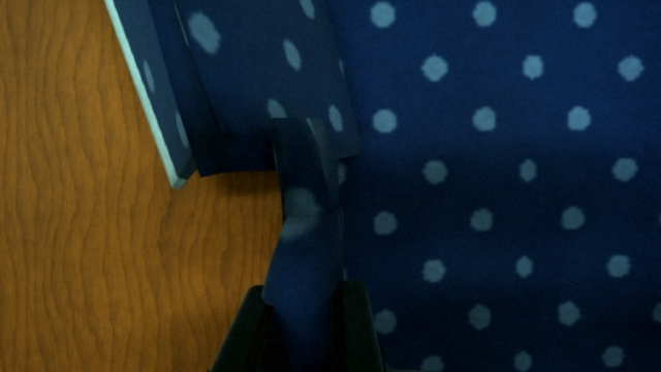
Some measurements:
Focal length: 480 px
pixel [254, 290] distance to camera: 8.2 cm
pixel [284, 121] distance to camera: 9.0 cm
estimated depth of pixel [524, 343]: 18.0 cm
